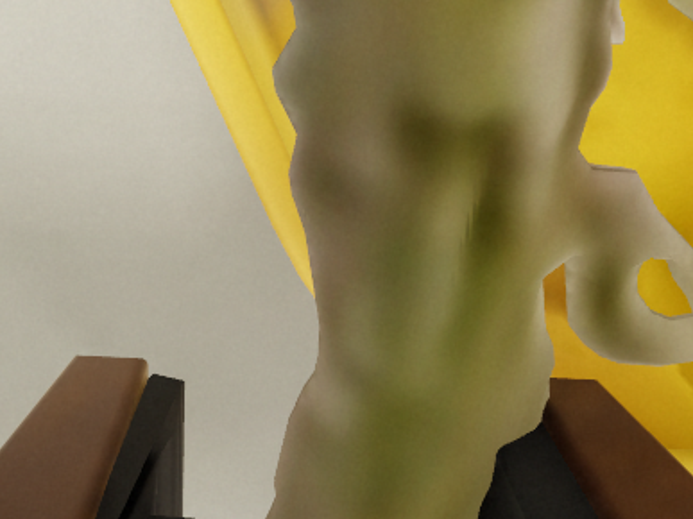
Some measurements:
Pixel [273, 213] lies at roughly 0.10 m from the camera.
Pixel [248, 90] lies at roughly 0.10 m from the camera.
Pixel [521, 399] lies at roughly 0.05 m from the camera.
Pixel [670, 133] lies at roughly 0.16 m from the camera.
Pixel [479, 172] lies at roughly 0.05 m from the camera.
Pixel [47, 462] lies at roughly 0.05 m from the camera.
